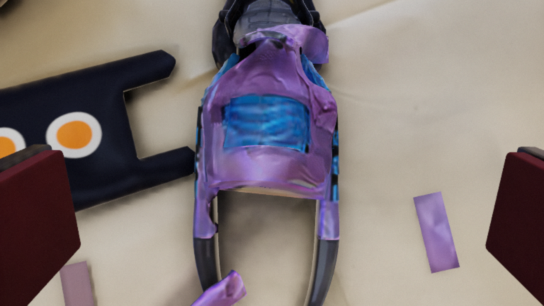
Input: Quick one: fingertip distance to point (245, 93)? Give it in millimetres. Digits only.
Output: 70
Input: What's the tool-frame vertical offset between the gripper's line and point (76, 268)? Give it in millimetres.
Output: 76 down
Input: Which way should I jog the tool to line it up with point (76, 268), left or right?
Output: left
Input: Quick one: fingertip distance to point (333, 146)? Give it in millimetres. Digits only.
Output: 85
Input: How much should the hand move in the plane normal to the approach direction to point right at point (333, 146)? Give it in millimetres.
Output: 25 right, then 13 down
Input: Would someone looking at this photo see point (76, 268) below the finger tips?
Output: yes
